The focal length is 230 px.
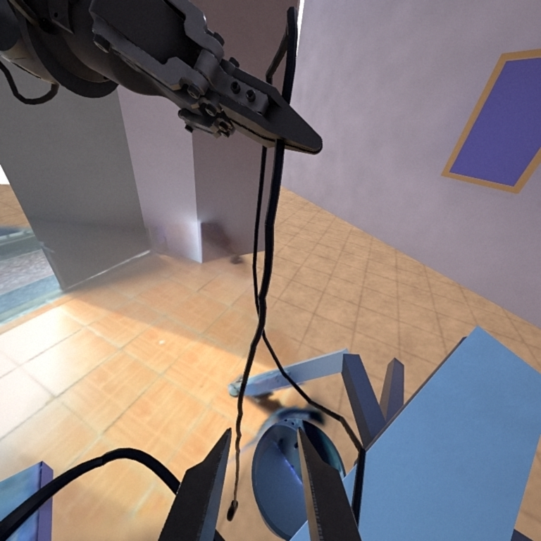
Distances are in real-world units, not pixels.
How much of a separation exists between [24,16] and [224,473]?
27.6 cm

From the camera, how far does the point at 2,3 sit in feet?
0.479

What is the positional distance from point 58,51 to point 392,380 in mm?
1273

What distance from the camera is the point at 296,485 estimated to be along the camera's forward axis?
0.760 metres

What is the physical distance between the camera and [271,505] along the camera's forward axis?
0.714 meters

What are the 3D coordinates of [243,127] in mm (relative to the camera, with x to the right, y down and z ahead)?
(-17, -89, 140)

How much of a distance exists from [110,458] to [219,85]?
0.241 m

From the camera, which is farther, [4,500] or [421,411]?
[421,411]

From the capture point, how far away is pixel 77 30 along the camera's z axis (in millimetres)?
134

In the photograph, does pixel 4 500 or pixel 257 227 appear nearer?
pixel 4 500

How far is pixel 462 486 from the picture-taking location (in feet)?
0.595

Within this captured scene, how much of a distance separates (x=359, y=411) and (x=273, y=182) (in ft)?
2.500

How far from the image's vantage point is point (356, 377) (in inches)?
29.02

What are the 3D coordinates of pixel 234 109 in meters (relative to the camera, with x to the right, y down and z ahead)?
(-0.020, -0.088, 0.124)

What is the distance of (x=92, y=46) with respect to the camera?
135 millimetres

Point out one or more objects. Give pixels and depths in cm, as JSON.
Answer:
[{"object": "black cord", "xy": [279, 164], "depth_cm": 13.1}]

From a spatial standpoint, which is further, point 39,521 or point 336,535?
point 39,521

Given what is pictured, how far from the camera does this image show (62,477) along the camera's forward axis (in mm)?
138
